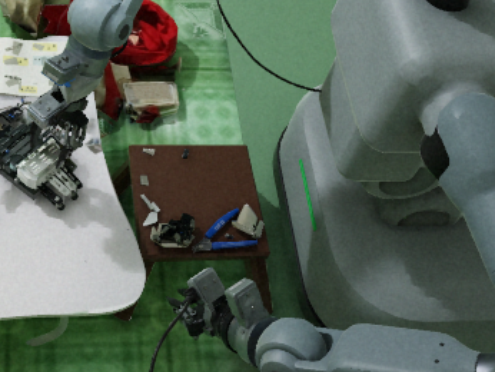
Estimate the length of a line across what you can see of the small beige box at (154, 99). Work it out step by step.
Actual span ≈ 13.1 cm
Edge pixels: (123, 99), (178, 99)
Span in pixels = 178 - 123 = 55 px
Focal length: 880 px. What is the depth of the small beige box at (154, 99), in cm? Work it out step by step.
Depth = focal length × actual span / span in pixels = 880 × 13.1 / 55 = 209.6 cm
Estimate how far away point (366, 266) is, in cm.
161.1
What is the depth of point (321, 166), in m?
1.742
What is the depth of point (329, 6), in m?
2.335
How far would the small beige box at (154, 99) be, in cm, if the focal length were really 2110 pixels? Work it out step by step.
Depth = focal length × actual span / span in pixels = 2110 × 13.1 / 55 = 502.6 cm
